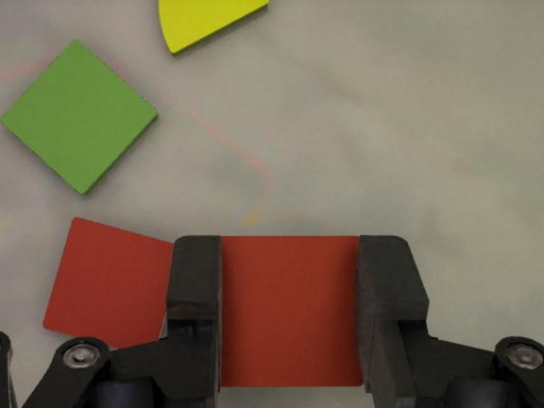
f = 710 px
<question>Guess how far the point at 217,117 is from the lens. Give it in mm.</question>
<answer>around 165 millimetres</answer>
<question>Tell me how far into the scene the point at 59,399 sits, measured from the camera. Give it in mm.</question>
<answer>around 86 millimetres</answer>
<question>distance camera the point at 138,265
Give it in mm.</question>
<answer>around 158 millimetres</answer>
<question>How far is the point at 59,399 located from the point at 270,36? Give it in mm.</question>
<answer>around 106 millimetres</answer>
